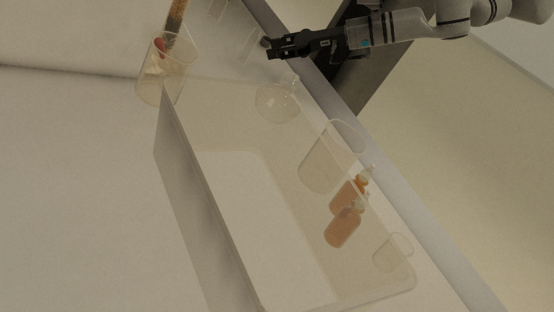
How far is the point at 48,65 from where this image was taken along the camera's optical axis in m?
0.666

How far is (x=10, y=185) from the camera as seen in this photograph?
51.0cm

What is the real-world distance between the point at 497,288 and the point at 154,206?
2.089 m

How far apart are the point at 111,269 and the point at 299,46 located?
53.1cm

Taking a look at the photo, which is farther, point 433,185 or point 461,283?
point 433,185

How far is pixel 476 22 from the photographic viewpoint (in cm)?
86.7

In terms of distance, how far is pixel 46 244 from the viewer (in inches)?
18.98

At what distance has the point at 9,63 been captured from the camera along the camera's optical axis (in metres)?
0.638

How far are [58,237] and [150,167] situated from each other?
16.4 cm

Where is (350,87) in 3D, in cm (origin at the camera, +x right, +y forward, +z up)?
(20.0, 128.0, 18.8)

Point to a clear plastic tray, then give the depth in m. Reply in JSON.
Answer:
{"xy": [260, 139], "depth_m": 0.761}

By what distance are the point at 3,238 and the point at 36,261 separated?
1.59 inches

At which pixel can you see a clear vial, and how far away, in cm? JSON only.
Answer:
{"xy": [252, 39], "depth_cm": 91.3}

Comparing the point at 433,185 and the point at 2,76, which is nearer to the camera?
the point at 2,76

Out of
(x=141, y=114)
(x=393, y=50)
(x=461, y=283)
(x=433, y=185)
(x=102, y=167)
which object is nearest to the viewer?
(x=102, y=167)

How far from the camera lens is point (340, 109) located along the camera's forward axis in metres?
1.030

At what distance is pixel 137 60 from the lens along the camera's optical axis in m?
0.728

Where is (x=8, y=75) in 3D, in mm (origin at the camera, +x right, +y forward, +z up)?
(-358, 625, 107)

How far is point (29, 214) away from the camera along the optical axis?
1.632 ft
